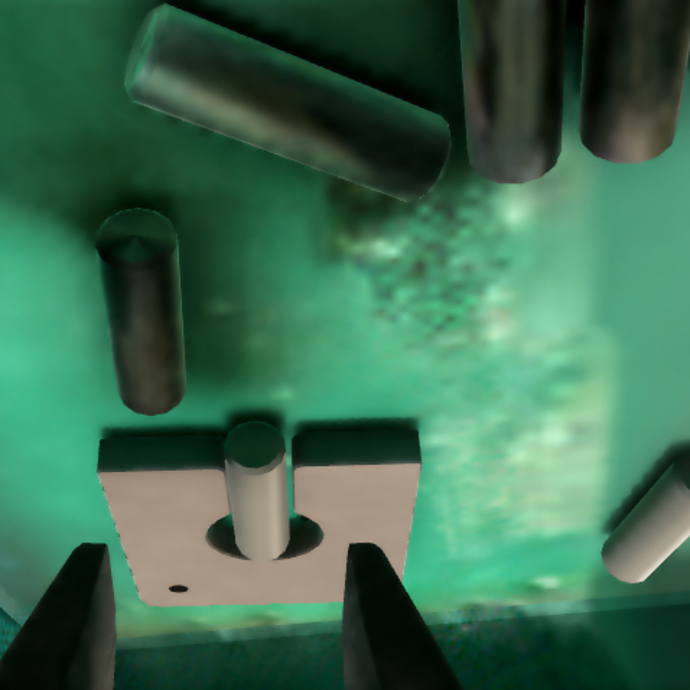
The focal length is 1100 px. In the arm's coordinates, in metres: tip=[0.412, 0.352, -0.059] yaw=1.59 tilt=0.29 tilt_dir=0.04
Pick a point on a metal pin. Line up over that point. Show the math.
Metal pin: at (142, 331)
Spot straight below the gripper: (230, 291)
Offset right in the image ≈ -0.011 m
Offset up in the image ≈ 0.005 m, after correcting for the viewing angle (in raw pixels, the point is below the landing spot)
Image right, in the arm's axes = (cos(yaw), sin(yaw)) = (cos(1.59), sin(1.59)) = (-0.019, 1.000)
Image up, in the arm's axes = (-sin(yaw), cos(yaw)) = (-1.000, -0.019)
Move = offset right × image right + offset up × image up = -0.011 × (-0.019, 1.000) + 0.005 × (-1.000, -0.019) = (-0.005, -0.011) m
Target = tip + move = (0.412, 0.352) + (-0.005, -0.011) = (0.407, 0.341) m
Length of the move = √((-0.005)² + (-0.011)²) = 0.012 m
Lined up to begin with (within 0.02 m)? 0.012 < 0.02, so yes
